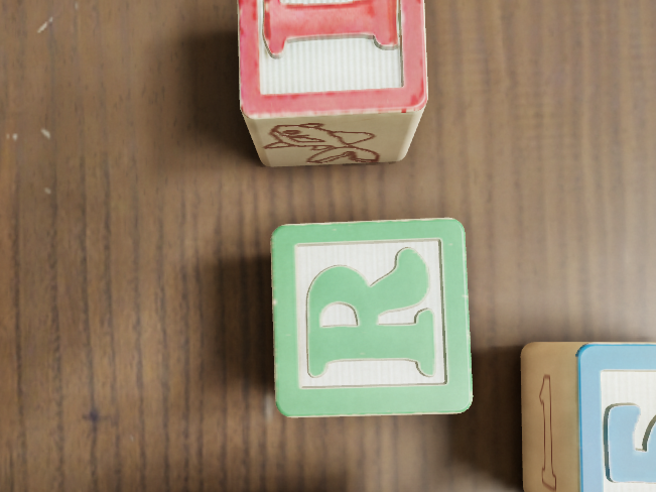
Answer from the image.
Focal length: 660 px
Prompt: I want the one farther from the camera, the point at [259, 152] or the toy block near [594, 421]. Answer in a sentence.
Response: My answer is the point at [259, 152].

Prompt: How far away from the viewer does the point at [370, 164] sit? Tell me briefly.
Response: 13.5 centimeters, roughly.

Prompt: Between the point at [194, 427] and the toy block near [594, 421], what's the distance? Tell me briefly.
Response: 7.3 centimeters

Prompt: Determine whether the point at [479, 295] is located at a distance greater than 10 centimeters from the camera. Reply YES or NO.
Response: YES

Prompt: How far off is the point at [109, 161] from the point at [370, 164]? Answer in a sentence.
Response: My estimate is 5.4 centimeters.

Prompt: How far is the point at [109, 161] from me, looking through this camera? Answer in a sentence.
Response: The camera is 13.6 centimeters from the point at [109, 161].

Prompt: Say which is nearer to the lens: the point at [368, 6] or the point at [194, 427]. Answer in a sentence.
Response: The point at [368, 6] is in front.

